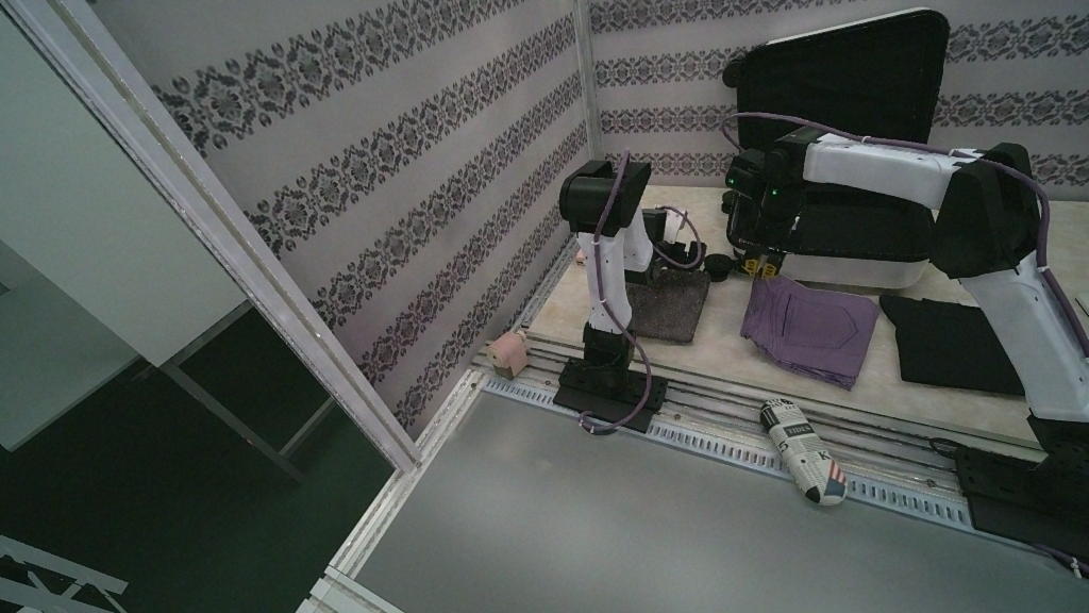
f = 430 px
Q: Give your best guess for how wide the newspaper print glasses case is.
A: 6.4 centimetres
Q: What's the distance to the purple folded trousers from the camera position?
A: 79.2 centimetres
Q: Of the two, the pink pencil sharpener and the newspaper print glasses case, which is closest to the camera?
A: The newspaper print glasses case
Q: Roughly how far is the pink pencil sharpener at (504,359) from the purple folded trousers at (826,348) in the actual scene?
A: 60.2 centimetres
